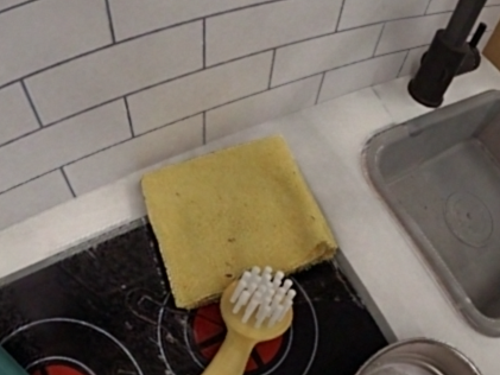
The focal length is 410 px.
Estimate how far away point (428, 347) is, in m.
0.201
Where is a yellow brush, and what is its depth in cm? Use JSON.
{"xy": [270, 318], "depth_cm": 21.5}
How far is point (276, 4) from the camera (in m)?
0.212
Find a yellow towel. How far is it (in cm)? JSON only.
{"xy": [198, 241], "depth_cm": 25.0}
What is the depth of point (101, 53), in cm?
18.9
